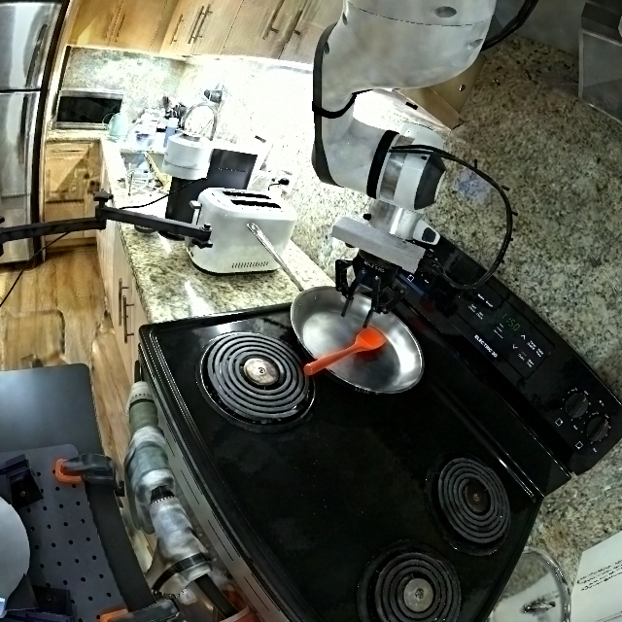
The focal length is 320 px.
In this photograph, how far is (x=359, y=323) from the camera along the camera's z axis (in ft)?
2.514

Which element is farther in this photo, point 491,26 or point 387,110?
point 387,110

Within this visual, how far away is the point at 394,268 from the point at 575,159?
1.618 feet

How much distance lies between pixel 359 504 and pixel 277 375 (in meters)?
0.258

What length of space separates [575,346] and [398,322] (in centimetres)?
43.4

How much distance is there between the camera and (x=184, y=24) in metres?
1.164

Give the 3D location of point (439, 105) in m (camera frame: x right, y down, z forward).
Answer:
(0.288, -0.460, 0.573)

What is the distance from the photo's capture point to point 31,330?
4.222 feet

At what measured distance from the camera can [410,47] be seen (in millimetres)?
150

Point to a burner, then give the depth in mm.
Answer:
(476, 497), 471 mm

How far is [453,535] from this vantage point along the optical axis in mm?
431

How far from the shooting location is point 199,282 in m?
0.778

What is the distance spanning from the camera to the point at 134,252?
76.7 centimetres

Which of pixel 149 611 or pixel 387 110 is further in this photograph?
pixel 387 110

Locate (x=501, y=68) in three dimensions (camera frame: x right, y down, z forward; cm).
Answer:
(45.8, -58.2, 51.2)

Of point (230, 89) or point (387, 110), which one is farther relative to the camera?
point (230, 89)

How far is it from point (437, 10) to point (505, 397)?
71.0cm

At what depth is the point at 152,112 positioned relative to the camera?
1516 millimetres

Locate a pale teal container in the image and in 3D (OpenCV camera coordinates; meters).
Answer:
[115,129], at (-1.241, -1.148, 1.532)

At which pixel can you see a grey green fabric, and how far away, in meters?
(139, 474), 0.386 meters
